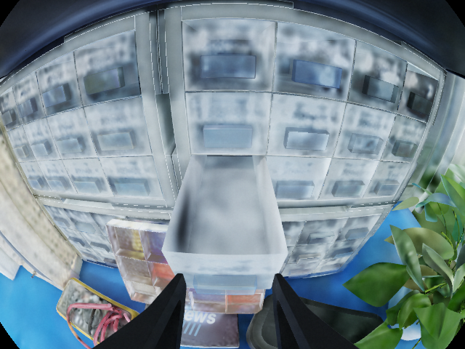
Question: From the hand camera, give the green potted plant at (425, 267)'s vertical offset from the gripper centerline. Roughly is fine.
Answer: Down by 4 inches.

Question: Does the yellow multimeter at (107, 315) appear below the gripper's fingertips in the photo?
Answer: Yep.

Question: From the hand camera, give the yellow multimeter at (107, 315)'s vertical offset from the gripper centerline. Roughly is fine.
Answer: Down by 7 inches.

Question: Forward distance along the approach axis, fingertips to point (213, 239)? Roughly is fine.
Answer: 2 inches.

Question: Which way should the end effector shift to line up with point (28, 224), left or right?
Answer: Left.

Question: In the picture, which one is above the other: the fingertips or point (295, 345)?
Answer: The fingertips.

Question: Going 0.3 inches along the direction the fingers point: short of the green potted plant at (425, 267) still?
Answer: Yep.

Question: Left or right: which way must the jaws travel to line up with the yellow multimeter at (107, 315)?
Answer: Left.

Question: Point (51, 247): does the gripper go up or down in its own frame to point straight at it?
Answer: Down.

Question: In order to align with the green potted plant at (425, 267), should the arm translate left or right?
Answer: Right.

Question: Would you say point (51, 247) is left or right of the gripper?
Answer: Left.

